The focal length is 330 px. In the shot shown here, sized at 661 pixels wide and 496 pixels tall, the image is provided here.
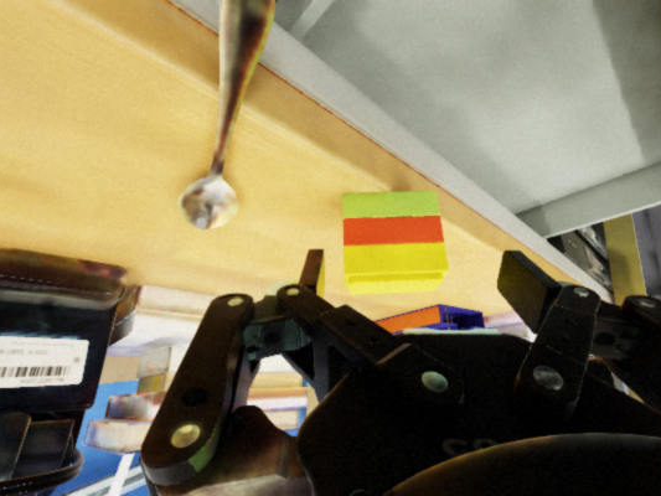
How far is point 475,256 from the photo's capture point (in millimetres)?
334

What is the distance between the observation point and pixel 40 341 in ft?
1.095

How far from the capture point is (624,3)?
250mm

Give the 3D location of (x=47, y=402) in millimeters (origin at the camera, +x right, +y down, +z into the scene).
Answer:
(-256, 141, 325)

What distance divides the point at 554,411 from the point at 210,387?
0.074 meters

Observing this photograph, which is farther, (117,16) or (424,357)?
(117,16)

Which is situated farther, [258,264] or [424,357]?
[258,264]

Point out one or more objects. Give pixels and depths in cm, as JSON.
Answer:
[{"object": "metal spoon", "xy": [200, 199], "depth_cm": 22.4}, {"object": "striped toy block", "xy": [428, 228], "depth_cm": 20.9}]

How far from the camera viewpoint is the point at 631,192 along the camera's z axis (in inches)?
17.60

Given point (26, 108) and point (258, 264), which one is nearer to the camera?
point (26, 108)

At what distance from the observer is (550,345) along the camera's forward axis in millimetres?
80

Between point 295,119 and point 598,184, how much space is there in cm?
53.0

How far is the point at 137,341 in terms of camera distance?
1.356 ft

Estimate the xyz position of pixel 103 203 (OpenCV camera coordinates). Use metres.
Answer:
(-0.153, -0.030, 0.238)

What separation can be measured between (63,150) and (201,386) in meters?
0.178

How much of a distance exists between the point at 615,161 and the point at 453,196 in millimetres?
331

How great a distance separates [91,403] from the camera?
0.343 meters

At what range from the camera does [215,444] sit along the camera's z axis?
68 millimetres
